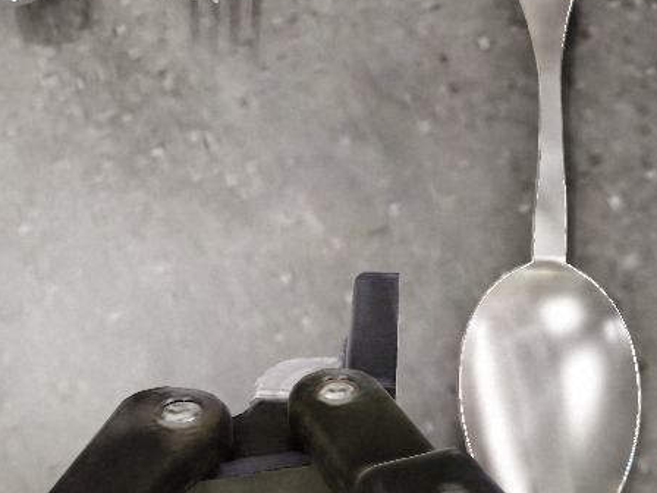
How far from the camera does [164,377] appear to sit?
0.762ft

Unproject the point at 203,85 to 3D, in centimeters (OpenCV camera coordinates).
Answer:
(-3.1, -4.0, 25.2)

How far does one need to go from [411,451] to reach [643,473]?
0.129 m

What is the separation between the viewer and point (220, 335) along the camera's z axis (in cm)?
23.4

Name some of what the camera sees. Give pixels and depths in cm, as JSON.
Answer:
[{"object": "silver spoon", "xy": [528, 374], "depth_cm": 22.6}]

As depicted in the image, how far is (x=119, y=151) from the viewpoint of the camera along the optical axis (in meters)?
0.248

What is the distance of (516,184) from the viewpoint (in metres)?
0.240

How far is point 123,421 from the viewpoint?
11.7cm

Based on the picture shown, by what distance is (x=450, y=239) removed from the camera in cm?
23.7

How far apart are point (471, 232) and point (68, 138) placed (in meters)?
0.101

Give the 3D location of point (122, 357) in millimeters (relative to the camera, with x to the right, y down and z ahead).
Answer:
(-48, 26, 234)

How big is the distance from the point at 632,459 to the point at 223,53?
0.136 metres

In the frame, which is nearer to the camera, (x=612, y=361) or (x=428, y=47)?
(x=612, y=361)

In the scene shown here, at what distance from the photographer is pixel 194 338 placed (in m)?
0.234

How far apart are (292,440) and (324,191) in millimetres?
125

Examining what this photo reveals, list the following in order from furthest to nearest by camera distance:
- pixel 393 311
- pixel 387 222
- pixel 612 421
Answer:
pixel 387 222 → pixel 612 421 → pixel 393 311

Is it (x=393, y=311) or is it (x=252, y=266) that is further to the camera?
(x=252, y=266)

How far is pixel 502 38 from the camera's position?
0.251 m
